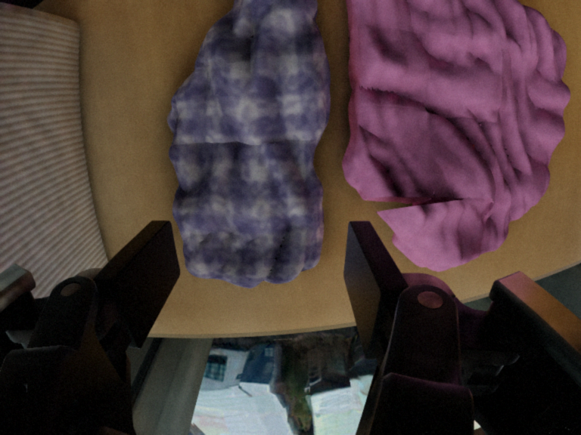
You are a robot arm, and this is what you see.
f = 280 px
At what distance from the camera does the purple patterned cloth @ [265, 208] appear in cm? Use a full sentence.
The depth of the purple patterned cloth @ [265, 208] is 21.4 cm.
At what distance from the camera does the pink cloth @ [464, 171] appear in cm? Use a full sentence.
The depth of the pink cloth @ [464, 171] is 17.5 cm.
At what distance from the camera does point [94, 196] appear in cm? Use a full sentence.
The depth of point [94, 196] is 25.2 cm.
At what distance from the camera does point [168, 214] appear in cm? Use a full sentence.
The depth of point [168, 214] is 26.0 cm.
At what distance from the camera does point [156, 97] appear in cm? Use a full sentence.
The depth of point [156, 97] is 21.6 cm.
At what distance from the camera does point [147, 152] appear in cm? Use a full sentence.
The depth of point [147, 152] is 23.6 cm.
